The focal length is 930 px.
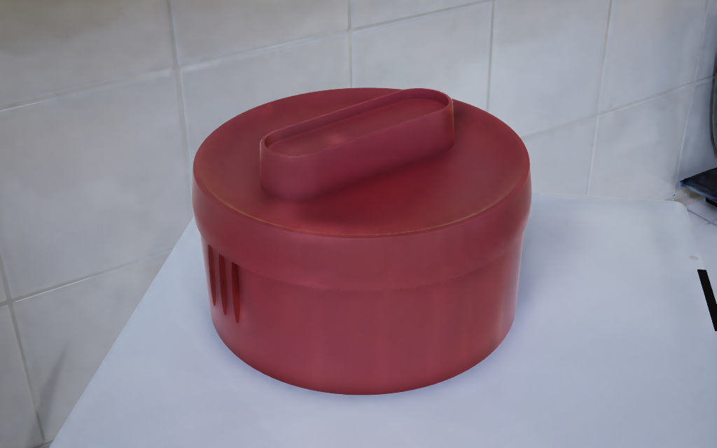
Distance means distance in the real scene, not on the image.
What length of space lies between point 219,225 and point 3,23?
0.219 meters

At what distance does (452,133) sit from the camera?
33.5 centimetres

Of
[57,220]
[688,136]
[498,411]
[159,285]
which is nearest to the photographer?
[498,411]

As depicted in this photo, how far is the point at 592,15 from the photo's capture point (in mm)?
669

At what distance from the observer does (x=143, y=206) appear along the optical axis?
53.3cm

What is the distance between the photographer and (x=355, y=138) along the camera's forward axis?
308mm

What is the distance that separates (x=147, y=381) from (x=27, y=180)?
0.217 m

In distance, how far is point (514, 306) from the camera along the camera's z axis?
1.100 feet

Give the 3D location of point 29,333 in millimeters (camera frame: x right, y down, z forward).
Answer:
(-186, 62, 527)

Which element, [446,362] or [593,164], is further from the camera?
[593,164]

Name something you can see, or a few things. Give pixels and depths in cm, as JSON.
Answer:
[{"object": "red container", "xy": [410, 197], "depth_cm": 30.4}]

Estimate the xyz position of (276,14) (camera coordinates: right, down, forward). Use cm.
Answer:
(-4.6, -11.9, 52.8)

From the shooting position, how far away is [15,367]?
20.94 inches

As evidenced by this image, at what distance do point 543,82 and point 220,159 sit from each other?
0.392m

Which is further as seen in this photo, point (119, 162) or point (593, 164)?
point (593, 164)

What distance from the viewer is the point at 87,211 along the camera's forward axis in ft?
1.689

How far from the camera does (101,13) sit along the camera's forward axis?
0.472m

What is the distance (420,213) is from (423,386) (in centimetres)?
5.9
